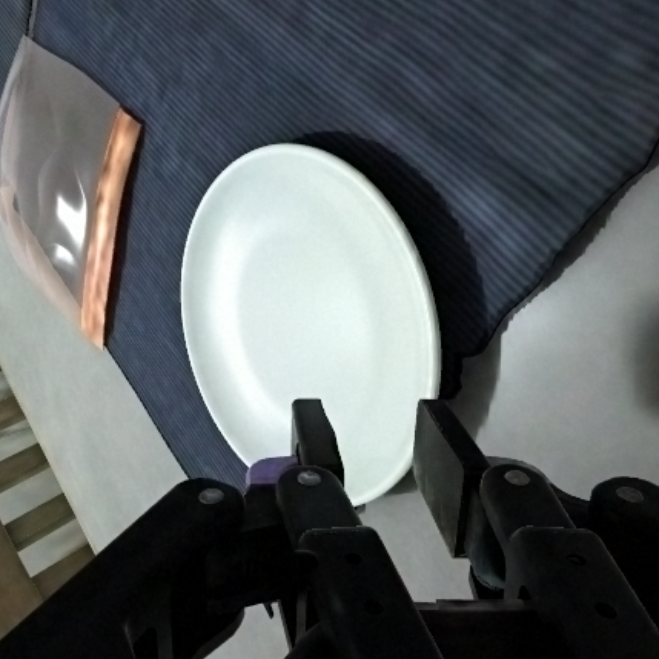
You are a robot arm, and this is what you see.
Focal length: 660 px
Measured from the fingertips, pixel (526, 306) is 0.065 metres away.
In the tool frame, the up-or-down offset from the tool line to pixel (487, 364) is 0.003 metres up.
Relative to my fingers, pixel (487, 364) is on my right.
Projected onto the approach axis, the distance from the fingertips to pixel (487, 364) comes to 0.039 metres.
